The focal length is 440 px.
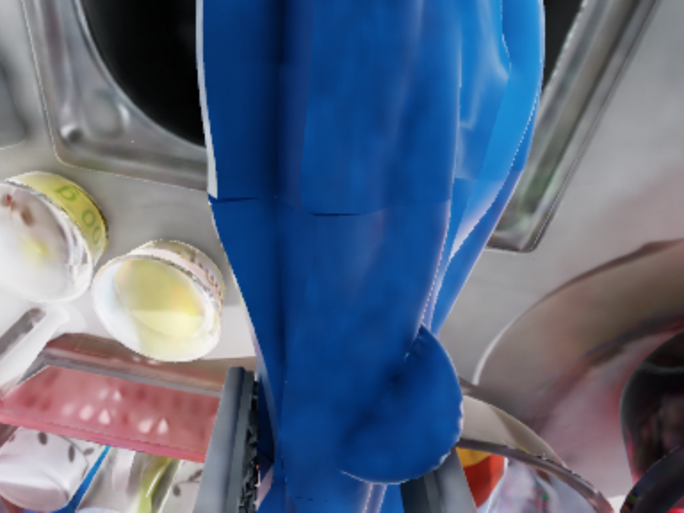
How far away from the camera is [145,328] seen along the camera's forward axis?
405mm

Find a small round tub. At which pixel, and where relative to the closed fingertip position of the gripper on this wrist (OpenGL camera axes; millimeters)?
(170, 293), offset (-147, 4, -266)

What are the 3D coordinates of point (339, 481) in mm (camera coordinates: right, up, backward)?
(-1, -48, -95)

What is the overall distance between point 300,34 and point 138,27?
1.180 feet

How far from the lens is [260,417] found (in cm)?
10.4

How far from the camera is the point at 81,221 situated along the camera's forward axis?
1.084 feet

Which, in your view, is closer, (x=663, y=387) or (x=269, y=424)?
(x=269, y=424)

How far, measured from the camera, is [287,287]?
3.20 inches

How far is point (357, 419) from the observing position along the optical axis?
9.2cm

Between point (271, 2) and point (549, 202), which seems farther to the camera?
point (549, 202)

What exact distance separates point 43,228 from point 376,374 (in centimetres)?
39.0

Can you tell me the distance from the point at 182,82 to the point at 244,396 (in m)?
0.36

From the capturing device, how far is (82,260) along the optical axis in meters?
0.38

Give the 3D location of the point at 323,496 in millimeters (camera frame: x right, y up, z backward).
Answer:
(-4, -52, -96)

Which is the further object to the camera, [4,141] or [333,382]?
[4,141]

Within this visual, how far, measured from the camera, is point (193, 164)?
13.52 inches

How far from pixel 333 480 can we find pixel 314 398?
20 mm

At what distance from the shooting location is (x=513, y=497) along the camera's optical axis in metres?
0.50

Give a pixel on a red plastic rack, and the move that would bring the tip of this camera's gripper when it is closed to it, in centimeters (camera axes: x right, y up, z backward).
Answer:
[111,414], offset (-19.5, -10.0, -25.6)
